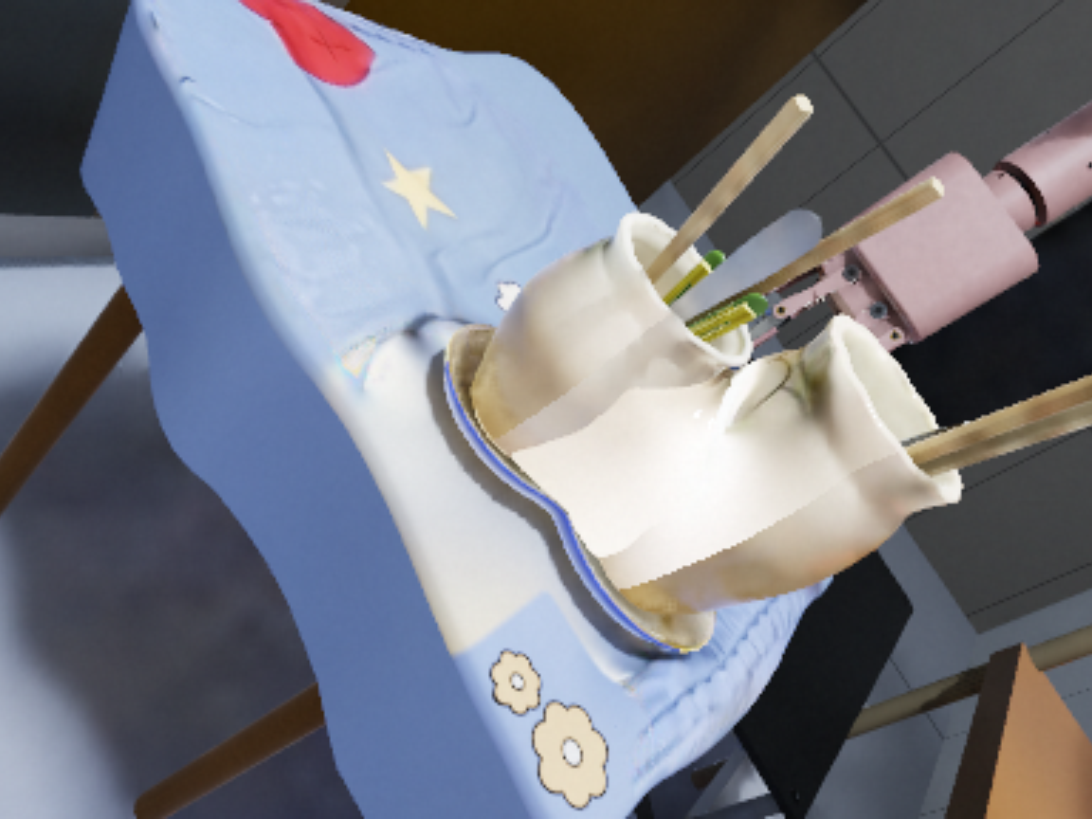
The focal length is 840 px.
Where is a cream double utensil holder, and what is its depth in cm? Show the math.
Location: (612, 391)
Opposite edges: (568, 253), (838, 572)
Size in the image = sqrt((838 - 568)^2 + (572 - 253)^2) = 418 px
Actual size: about 17.3 cm
Distance = focal length * actual size / size in the image = 840 * 17.3 / 418 = 34.8 cm
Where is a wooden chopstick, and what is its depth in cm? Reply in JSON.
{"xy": [794, 106], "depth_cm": 24.8}
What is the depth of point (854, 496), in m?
0.324
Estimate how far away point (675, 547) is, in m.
0.363
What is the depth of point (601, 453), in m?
0.362
